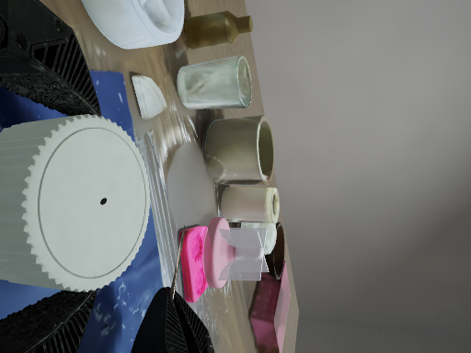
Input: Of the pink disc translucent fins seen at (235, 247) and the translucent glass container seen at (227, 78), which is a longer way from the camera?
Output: pink disc translucent fins
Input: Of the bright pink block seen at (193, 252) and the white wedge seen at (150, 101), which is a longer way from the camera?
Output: bright pink block
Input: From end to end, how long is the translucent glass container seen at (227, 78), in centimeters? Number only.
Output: 8.6
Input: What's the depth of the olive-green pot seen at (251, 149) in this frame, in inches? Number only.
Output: 15.9
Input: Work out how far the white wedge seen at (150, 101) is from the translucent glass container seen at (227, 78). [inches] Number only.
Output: 3.4
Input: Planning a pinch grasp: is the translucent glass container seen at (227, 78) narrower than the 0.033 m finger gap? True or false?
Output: False
